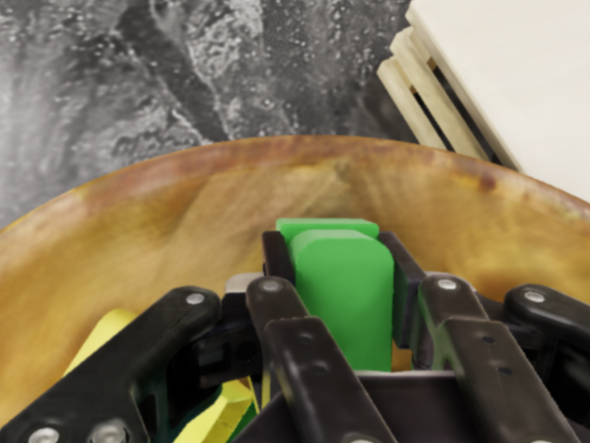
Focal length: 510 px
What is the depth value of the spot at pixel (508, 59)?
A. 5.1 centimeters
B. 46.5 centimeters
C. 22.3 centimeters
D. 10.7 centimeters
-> C
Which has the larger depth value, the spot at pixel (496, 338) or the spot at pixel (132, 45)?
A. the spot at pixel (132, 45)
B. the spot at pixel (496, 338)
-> A
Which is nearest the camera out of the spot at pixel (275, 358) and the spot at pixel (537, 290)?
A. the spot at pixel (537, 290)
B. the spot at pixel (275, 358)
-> B
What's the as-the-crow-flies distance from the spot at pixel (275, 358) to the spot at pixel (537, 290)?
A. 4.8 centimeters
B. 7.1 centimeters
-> B
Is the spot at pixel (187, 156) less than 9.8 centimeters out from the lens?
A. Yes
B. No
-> B
